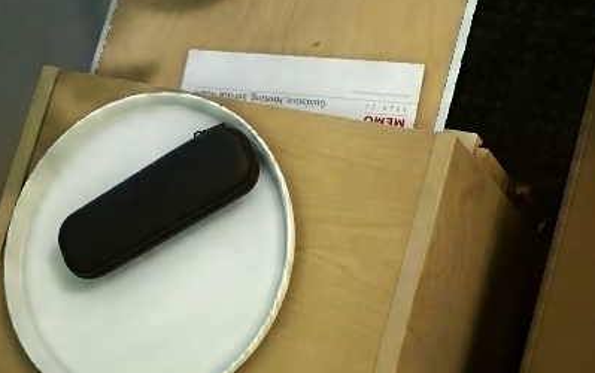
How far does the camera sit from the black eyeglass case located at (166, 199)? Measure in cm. 88.8 centimeters
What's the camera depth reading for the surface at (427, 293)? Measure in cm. 86.3 centimeters
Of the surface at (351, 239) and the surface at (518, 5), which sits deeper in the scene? the surface at (518, 5)
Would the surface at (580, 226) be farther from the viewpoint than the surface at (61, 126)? no
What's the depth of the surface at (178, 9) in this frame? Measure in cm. 102.8 centimeters
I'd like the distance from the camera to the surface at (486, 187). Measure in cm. 96.2 centimeters
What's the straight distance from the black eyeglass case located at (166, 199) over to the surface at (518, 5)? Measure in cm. 92.5 centimeters
